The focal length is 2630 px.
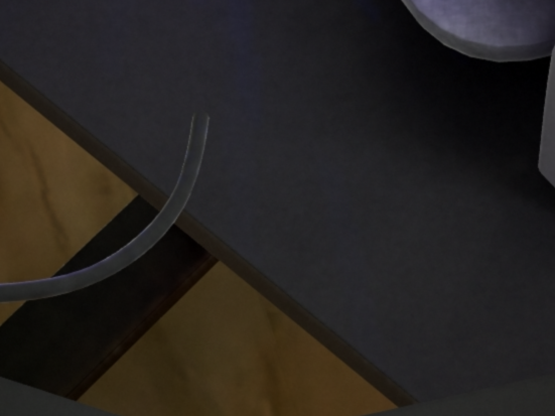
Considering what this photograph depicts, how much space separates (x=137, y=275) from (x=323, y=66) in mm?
719

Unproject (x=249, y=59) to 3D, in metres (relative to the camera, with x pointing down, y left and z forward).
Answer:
(-0.060, 0.011, 1.067)

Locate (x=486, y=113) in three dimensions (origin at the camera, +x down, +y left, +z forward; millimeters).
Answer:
(-38, -84, 1057)

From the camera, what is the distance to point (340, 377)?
5.981ft

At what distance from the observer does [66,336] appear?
174.5cm

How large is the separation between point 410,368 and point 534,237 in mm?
76

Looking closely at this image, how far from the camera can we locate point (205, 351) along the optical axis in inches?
72.06

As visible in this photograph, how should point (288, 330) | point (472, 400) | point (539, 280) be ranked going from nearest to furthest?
point (472, 400), point (539, 280), point (288, 330)

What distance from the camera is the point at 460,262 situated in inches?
40.31

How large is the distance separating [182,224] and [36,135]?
881 millimetres

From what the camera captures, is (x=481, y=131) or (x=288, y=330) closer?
(x=481, y=131)

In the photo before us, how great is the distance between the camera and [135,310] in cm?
175.6

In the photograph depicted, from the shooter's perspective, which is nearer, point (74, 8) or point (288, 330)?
point (74, 8)

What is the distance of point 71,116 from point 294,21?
101mm

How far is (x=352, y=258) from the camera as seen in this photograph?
1.024 meters

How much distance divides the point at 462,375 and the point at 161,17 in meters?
0.199

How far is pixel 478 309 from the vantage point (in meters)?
1.014

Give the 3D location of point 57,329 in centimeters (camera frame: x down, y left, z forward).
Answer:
(8.1, 14.6, 174.8)

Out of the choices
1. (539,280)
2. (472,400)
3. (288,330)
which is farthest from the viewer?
(288,330)

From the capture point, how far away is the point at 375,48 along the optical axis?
3.514ft

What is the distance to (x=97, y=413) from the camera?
0.742 metres

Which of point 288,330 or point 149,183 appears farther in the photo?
point 288,330

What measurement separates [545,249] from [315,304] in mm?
93
